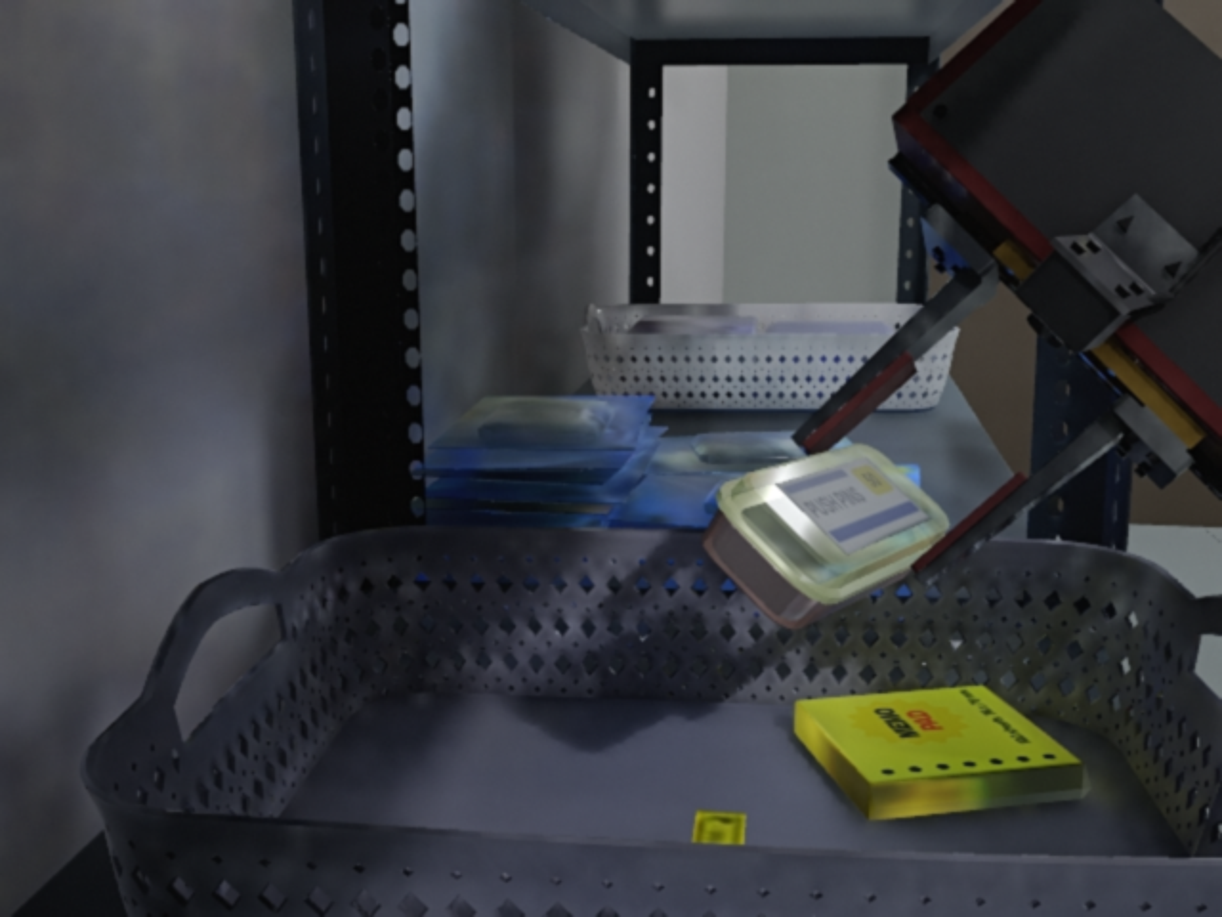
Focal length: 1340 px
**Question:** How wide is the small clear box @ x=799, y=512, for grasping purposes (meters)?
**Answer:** 0.044

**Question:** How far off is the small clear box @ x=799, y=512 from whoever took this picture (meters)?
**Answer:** 0.368

